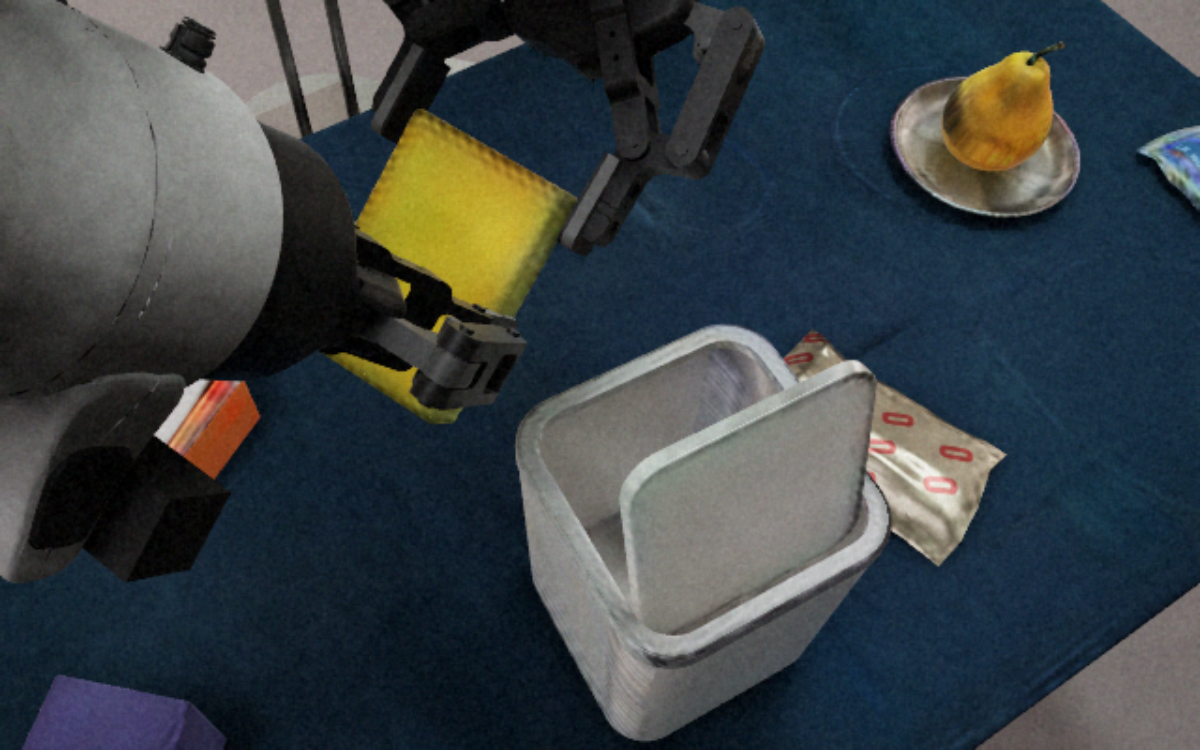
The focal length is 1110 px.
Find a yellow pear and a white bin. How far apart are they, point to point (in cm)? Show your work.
Yellow pear: pixel (992, 98), depth ≈ 76.6 cm
White bin: pixel (677, 503), depth ≈ 42.7 cm
Difference in the image plane ≈ 34.1 cm
Depth difference = 76.6 - 42.7 = 33.9 cm
Total distance = √(difference in the image plane² + depth difference²) = √(34.1² + 33.9²) = 48.1 cm
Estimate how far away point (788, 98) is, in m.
0.870
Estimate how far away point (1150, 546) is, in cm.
67.9
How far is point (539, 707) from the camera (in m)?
0.613
